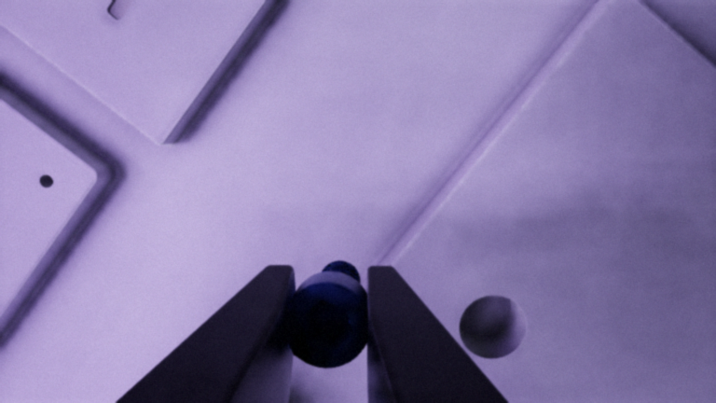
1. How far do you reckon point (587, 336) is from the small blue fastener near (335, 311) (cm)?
8.2 centimetres
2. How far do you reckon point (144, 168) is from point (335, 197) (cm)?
5.3 centimetres
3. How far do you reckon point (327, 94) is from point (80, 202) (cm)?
7.1 centimetres
